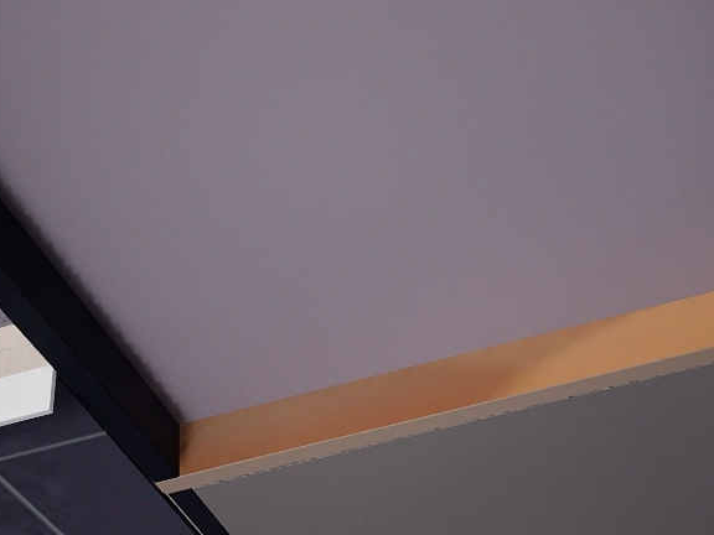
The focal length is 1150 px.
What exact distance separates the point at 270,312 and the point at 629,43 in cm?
19.0

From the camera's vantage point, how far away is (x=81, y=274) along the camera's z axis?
0.47 m

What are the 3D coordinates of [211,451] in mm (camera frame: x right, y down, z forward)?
(-68, 86, 538)

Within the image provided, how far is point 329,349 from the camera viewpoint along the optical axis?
20.46 inches

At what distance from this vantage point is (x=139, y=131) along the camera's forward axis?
41.1 cm

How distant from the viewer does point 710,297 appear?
1.687ft

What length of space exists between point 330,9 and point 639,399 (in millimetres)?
248

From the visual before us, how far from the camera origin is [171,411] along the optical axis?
0.54 m

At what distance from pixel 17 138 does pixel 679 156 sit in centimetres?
24.9

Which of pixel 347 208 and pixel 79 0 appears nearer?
pixel 79 0

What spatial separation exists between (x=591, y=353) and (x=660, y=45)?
16.1 centimetres

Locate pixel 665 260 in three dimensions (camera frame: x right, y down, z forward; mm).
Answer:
(133, -3, 495)

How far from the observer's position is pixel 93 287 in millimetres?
472

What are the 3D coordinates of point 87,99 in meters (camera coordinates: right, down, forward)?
(-0.093, -0.058, 0.397)

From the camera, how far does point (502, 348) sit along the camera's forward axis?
52.9 cm

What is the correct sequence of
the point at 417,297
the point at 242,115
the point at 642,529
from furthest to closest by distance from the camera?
the point at 642,529
the point at 417,297
the point at 242,115

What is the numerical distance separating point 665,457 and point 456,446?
110 millimetres

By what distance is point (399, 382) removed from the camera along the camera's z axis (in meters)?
0.53

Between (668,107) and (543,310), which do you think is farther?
(543,310)

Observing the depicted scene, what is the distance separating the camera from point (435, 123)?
42.1 centimetres

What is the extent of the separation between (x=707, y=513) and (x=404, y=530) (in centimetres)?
16.6

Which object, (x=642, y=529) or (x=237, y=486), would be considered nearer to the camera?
(x=237, y=486)

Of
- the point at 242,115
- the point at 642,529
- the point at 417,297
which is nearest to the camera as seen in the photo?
the point at 242,115
